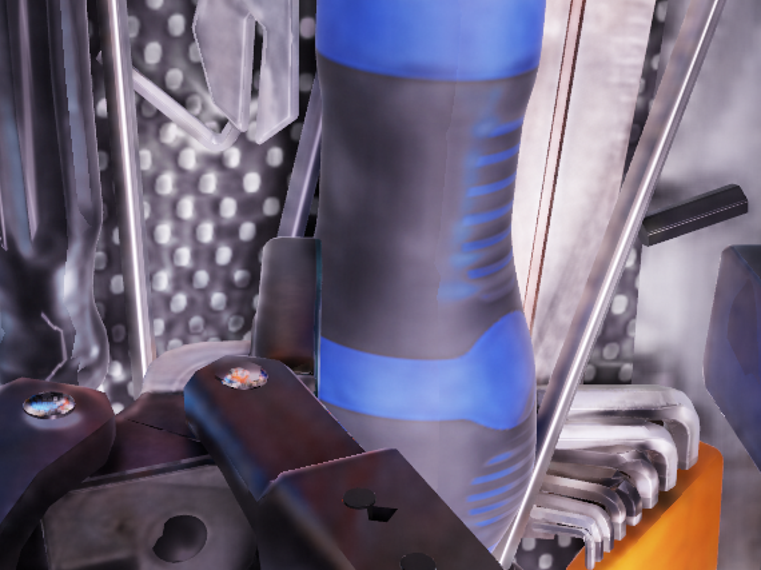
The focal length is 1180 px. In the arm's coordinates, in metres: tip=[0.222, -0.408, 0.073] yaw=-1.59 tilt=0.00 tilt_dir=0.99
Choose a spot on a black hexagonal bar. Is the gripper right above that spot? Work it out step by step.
Black hexagonal bar: at (657, 227)
Spot straight below the gripper: (494, 261)
Gap right in the picture ≈ 0.032 m
Gap up in the picture ≈ -0.003 m
Picture right, in the arm's axes = (cos(yaw), sin(yaw)) = (cos(-1.59), sin(-1.59)) = (-0.019, -1.000)
Picture up, in the arm's axes = (-sin(yaw), cos(yaw)) = (1.000, -0.019)
Move = gap right × picture right + gap up × picture up = 0.032 × (-0.019, -1.000) + (-0.003) × (1.000, -0.019) = (-0.004, -0.032) m
Target = tip + move = (0.222, -0.408) + (-0.004, -0.032) = (0.218, -0.440) m
Length of the move = √((-0.004)² + (-0.032)²) = 0.032 m
Lined up (within 0.02 m)? 0.032 ≥ 0.02, so no
